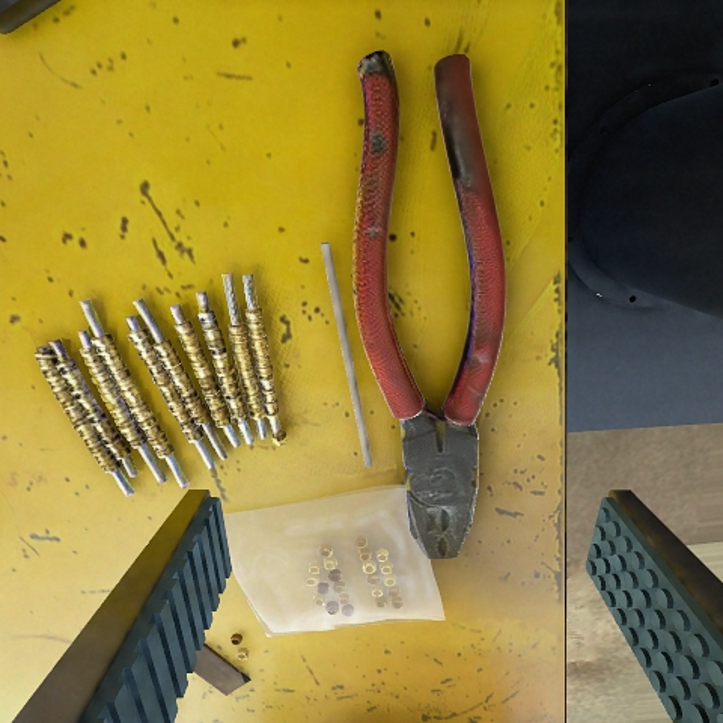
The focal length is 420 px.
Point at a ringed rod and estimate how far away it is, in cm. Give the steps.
Location: (154, 360)
Edge pixels: (127, 316), (213, 465)
Size in pixels = sqrt((213 - 127)^2 + (465 - 316)^2) = 172 px
Real size: about 7.1 cm
Depth = focal length * real size / size in pixels = 420 * 7.1 / 172 = 17.3 cm
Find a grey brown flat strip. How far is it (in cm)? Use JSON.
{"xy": [222, 675], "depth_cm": 23.7}
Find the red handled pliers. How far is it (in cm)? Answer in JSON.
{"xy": [427, 463], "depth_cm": 17.3}
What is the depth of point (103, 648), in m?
0.061
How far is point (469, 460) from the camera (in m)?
0.172
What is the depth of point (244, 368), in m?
0.163
